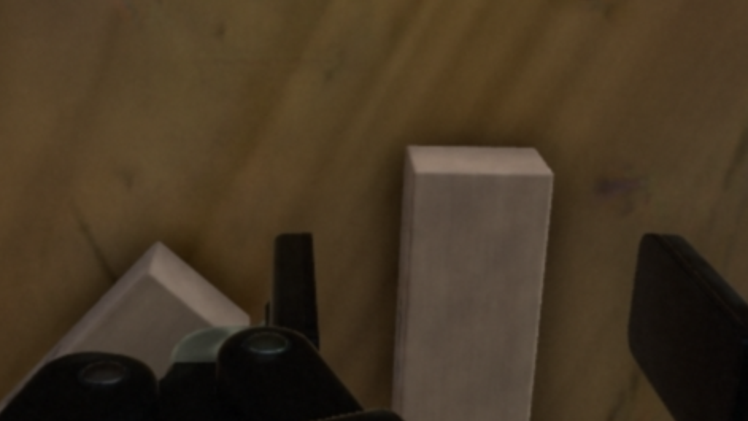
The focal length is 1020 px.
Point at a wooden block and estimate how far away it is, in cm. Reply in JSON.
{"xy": [501, 245], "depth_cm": 18.5}
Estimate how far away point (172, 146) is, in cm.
19.6
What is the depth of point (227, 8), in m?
0.188
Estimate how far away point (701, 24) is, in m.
0.188
